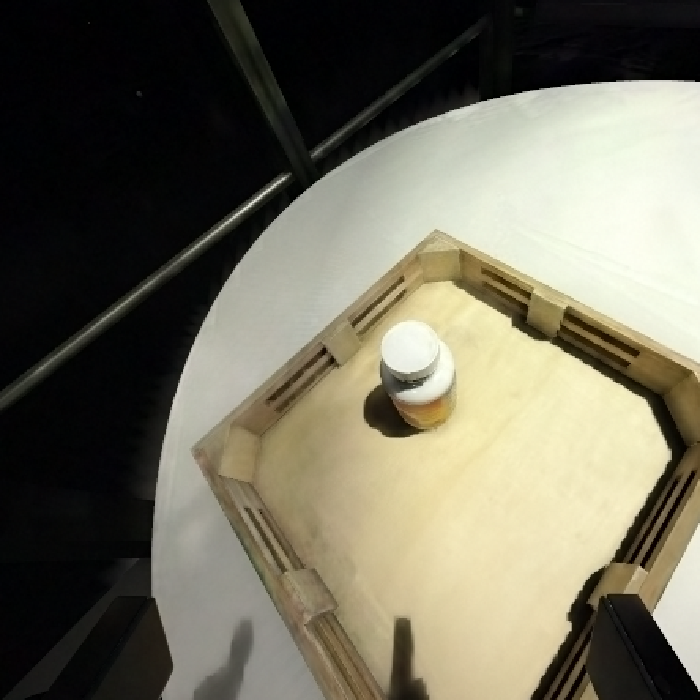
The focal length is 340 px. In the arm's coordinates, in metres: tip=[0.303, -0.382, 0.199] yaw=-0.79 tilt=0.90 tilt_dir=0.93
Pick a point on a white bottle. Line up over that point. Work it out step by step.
White bottle: at (423, 409)
Going straight down, the gripper lands at: (446, 552)
Gap right in the image ≈ -0.006 m
Gap up in the image ≈ 0.086 m
Image right, in the arm's axes = (cos(yaw), sin(yaw)) = (cos(-0.79), sin(-0.79)) = (0.704, -0.710)
Image up, in the arm's axes = (-sin(yaw), cos(yaw)) = (0.710, 0.704)
Move = gap right × image right + gap up × image up = -0.006 × (0.704, -0.710) + 0.086 × (0.710, 0.704) = (0.057, 0.065) m
Target = tip + move = (0.303, -0.382) + (0.057, 0.065) = (0.360, -0.317) m
Length of the move = √(0.057² + 0.065²) = 0.086 m
Lined up to begin with (within 0.02 m)? 0.086 ≥ 0.02, so no
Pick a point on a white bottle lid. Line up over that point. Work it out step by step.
White bottle lid: at (410, 355)
Going straight down, the gripper lands at: (446, 552)
Gap right in the image ≈ -0.008 m
Gap up in the image ≈ 0.107 m
Image right, in the arm's axes = (cos(yaw), sin(yaw)) = (cos(-0.79), sin(-0.79)) = (0.704, -0.710)
Image up, in the arm's axes = (-sin(yaw), cos(yaw)) = (0.710, 0.704)
Move = gap right × image right + gap up × image up = -0.008 × (0.704, -0.710) + 0.107 × (0.710, 0.704) = (0.070, 0.081) m
Target = tip + move = (0.303, -0.382) + (0.070, 0.081) = (0.373, -0.301) m
Length of the move = √(0.070² + 0.081²) = 0.107 m
Lined up to begin with (within 0.02 m)? 0.107 ≥ 0.02, so no
